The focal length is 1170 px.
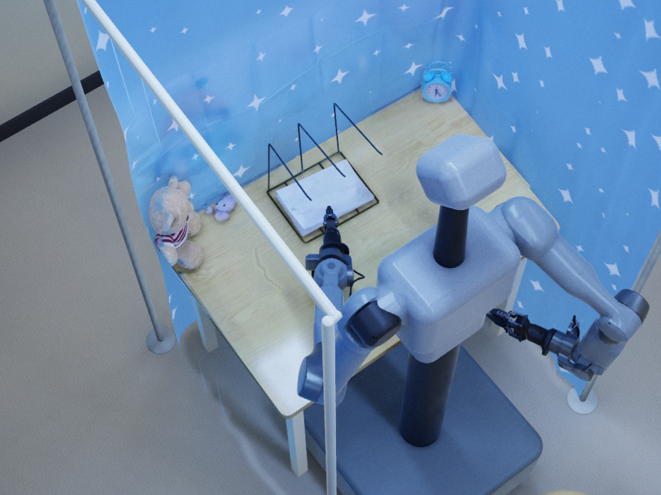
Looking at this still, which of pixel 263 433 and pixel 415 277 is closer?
pixel 415 277

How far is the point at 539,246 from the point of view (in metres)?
2.703

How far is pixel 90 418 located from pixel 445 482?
3.978 ft

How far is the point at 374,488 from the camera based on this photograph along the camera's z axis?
352.4 centimetres

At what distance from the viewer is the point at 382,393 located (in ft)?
12.040

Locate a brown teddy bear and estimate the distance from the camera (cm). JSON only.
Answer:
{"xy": [168, 213], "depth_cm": 309.9}

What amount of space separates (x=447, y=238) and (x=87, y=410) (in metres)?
1.823

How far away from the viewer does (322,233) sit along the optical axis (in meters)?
3.377

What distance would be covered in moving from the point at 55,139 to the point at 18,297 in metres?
0.668

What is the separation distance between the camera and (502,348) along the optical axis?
4012 millimetres

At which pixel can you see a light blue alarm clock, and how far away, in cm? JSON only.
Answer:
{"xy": [437, 87], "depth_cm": 356.0}

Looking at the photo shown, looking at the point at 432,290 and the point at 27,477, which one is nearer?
the point at 432,290

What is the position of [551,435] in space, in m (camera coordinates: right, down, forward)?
(0.730, 0.619, 3.863)

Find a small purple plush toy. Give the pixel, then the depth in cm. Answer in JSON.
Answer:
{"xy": [228, 200], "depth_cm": 340.7}

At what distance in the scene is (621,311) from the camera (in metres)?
2.748

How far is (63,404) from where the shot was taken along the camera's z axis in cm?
392.6

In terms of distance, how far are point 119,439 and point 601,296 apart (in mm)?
1819

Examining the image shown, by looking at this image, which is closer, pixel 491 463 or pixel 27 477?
pixel 491 463

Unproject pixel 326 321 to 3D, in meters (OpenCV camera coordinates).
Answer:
(-0.006, 0.121, 1.919)

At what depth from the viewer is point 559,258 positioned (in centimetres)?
272.8
